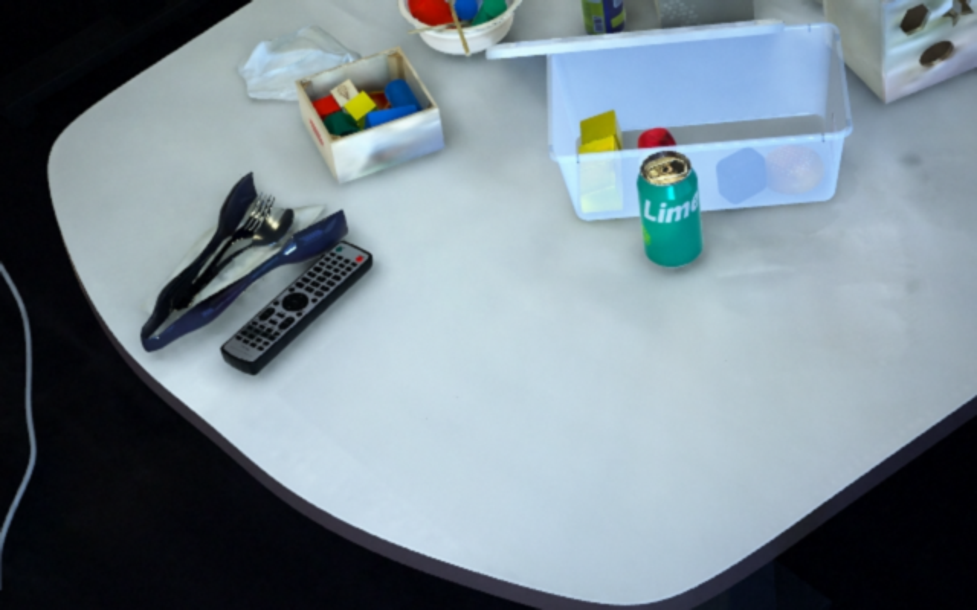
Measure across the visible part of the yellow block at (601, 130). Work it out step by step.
Physical span ≈ 4.7 cm
Edge pixels: (580, 130), (621, 130)
Apparent span = 621 − 580 = 41 px
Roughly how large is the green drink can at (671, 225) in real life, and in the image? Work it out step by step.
Physical span ≈ 12.6 cm
Edge pixels: (663, 150), (676, 266)
Apparent span = √((676 − 663)² + (266 − 150)²) = 117 px
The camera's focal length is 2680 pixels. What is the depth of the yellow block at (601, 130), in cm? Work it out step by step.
Distance = focal length × physical span / apparent span = 2680 × 4.7 / 41 = 307.2 cm
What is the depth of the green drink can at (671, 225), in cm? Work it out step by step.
Distance = focal length × physical span / apparent span = 2680 × 12.6 / 117 = 288.6 cm
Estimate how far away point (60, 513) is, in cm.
377.1
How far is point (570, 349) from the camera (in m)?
2.81
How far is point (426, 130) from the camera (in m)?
3.05
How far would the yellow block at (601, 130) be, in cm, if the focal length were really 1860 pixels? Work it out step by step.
Distance = focal length × physical span / apparent span = 1860 × 4.7 / 41 = 213.2 cm
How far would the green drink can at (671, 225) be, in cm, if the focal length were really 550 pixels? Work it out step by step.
Distance = focal length × physical span / apparent span = 550 × 12.6 / 117 = 59.2 cm
